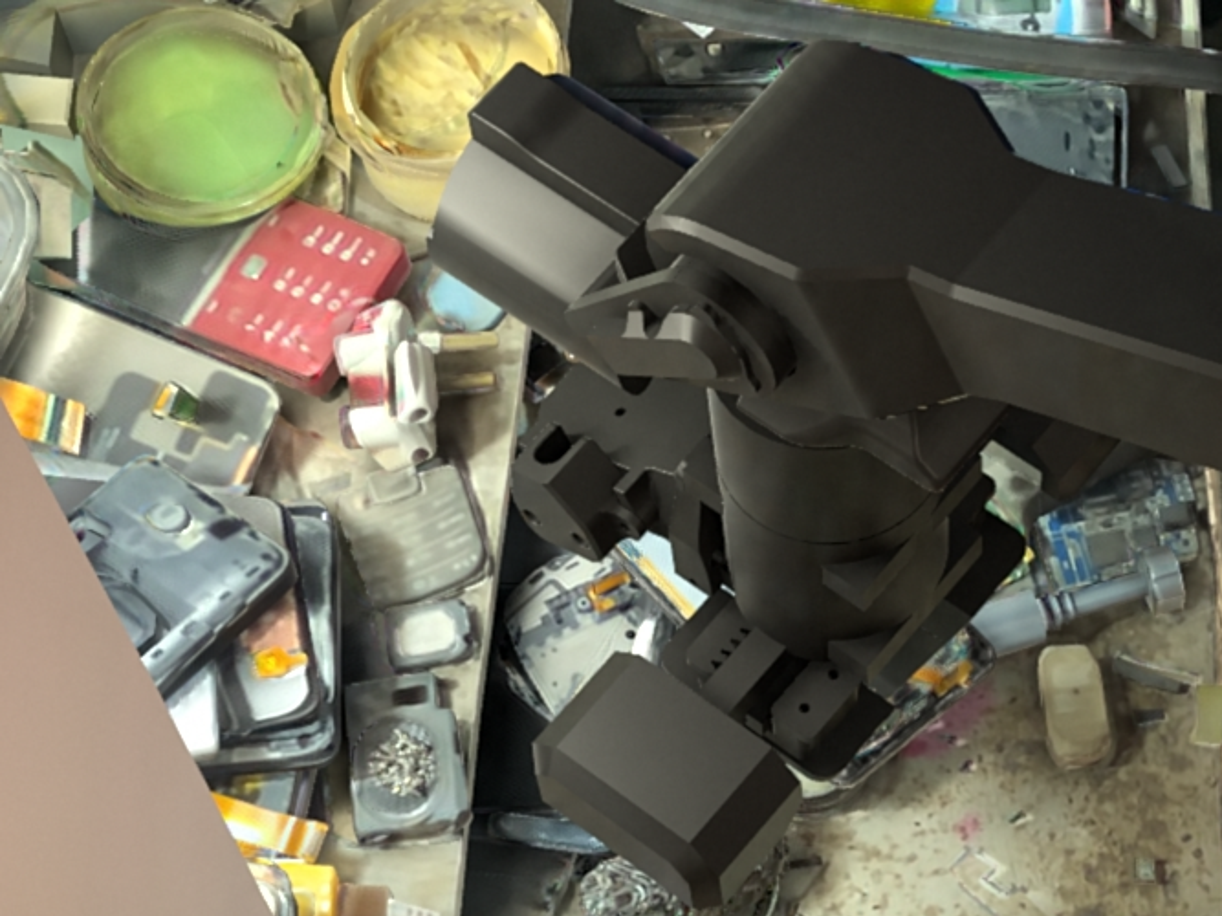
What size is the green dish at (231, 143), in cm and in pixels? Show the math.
Physical size ≈ 7.5 cm
Opposite edges: (90, 174), (311, 63)
Apparent size = √((311 - 90)² + (174 - 63)²) = 247 px
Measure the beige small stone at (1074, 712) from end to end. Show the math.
Physical size ≈ 3.7 cm
Opposite edges: (1066, 644), (1081, 767)
Apparent size = √((1081 - 1066)² + (767 - 644)²) = 124 px
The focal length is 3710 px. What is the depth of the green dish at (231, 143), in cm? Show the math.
Depth = focal length × physical size / apparent size = 3710 × 7.5 / 247 = 112.7 cm
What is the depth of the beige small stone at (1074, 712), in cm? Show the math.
Depth = focal length × physical size / apparent size = 3710 × 3.7 / 124 = 110.7 cm
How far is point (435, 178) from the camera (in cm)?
111.0
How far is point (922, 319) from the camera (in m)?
0.777
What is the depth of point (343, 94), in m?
1.120
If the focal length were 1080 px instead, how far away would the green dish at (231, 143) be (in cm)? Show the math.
Depth = focal length × physical size / apparent size = 1080 × 7.5 / 247 = 32.8 cm
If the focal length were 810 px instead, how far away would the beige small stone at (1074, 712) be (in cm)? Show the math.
Depth = focal length × physical size / apparent size = 810 × 3.7 / 124 = 24.2 cm
